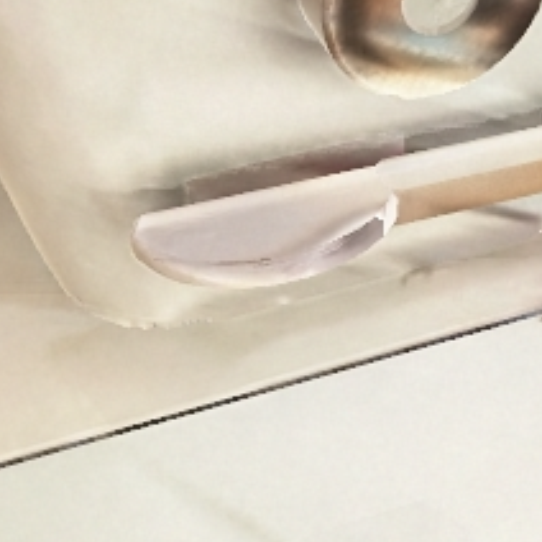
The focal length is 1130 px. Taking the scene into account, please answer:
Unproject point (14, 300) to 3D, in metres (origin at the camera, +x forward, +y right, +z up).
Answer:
(0.334, -0.073, -0.009)

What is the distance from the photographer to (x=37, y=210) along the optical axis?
0.301 m

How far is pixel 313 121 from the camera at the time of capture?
11.14 inches

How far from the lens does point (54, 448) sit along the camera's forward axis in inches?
11.70

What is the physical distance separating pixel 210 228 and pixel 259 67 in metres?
0.039

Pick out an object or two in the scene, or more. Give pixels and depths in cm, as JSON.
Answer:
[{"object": "sewing machine lever", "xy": [246, 236], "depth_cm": 26.7}]

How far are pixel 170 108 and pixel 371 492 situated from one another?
0.104 meters

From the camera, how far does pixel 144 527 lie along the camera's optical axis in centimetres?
27.5

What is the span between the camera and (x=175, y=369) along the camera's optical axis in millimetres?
311

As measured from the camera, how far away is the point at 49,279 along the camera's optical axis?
13.35 inches

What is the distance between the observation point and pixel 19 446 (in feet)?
0.976

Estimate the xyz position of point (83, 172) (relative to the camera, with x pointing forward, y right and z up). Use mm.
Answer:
(280, -44, 23)

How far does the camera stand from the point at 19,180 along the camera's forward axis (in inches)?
11.58
